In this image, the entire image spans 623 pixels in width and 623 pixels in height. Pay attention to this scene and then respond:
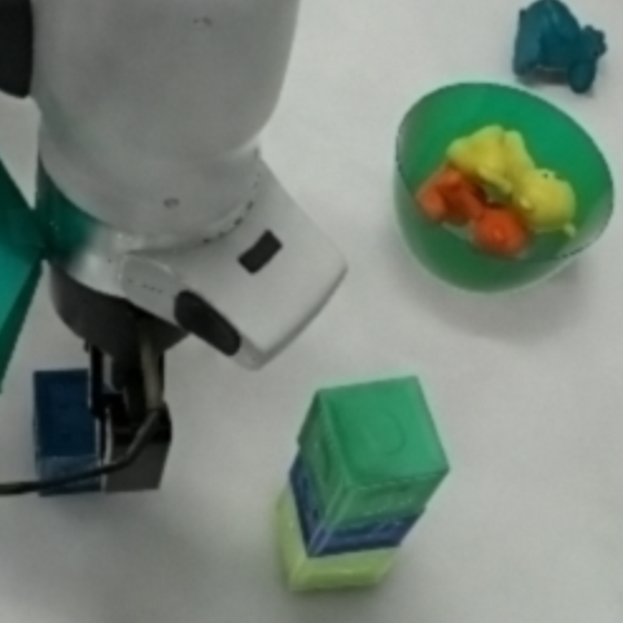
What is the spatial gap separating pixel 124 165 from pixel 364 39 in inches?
22.58

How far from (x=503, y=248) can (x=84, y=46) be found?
0.48 metres

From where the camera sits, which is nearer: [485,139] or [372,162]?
[485,139]

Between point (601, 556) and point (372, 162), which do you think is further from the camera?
point (372, 162)

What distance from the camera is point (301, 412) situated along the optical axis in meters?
0.77

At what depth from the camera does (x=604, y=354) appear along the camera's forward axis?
0.85 metres

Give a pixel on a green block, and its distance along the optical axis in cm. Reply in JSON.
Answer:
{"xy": [346, 467], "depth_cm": 57.2}

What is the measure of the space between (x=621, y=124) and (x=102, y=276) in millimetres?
614

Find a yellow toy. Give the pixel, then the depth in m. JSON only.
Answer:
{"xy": [483, 150], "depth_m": 0.835}

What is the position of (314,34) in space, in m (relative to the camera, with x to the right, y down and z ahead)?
(0.002, -0.217, 0.964)

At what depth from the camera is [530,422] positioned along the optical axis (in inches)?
31.75

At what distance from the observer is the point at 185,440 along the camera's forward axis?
74.4 centimetres

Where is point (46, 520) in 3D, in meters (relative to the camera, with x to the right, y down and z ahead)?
(-0.151, 0.120, 0.696)

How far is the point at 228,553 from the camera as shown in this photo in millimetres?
709

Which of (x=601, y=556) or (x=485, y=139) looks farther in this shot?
(x=485, y=139)

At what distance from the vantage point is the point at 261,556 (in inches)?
28.07

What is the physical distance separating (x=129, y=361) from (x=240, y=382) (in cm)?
23.2

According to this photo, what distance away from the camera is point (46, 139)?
46.1cm

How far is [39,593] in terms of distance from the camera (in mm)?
672

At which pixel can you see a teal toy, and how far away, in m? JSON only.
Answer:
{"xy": [571, 51], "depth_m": 0.968}
